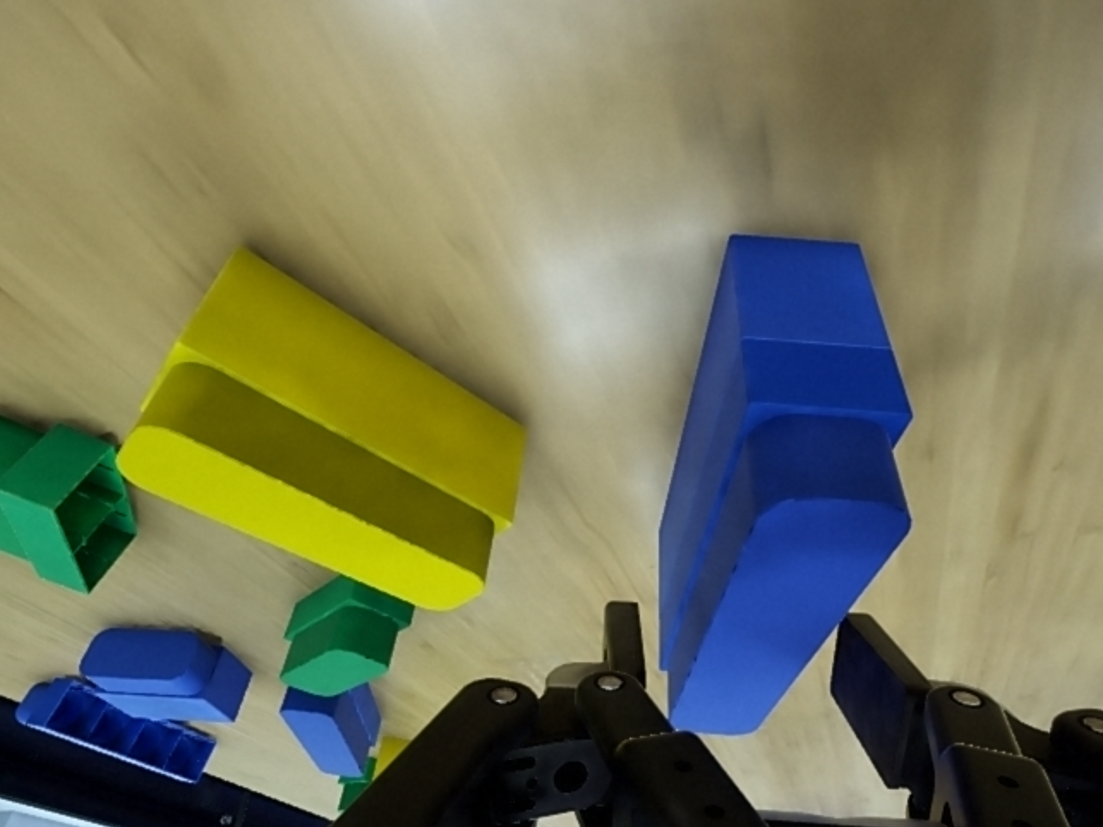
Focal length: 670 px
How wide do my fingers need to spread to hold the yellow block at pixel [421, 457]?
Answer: about 6.4 cm
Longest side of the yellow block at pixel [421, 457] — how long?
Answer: about 9.1 cm
